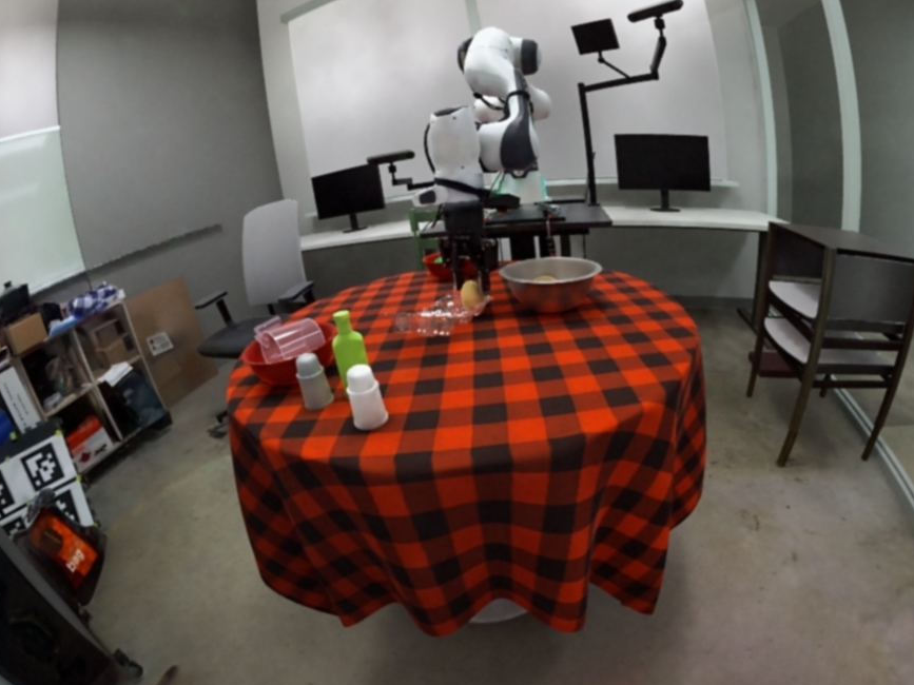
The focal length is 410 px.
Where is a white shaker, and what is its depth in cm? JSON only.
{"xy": [375, 413], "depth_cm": 46.7}
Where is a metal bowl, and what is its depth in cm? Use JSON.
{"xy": [571, 281], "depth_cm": 67.0}
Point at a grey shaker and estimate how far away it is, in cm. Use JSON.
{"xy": [307, 365], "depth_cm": 50.6}
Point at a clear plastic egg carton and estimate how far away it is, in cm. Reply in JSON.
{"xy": [432, 326], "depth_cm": 62.9}
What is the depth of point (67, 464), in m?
1.203
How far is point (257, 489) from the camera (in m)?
0.594
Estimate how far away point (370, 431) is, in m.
0.466
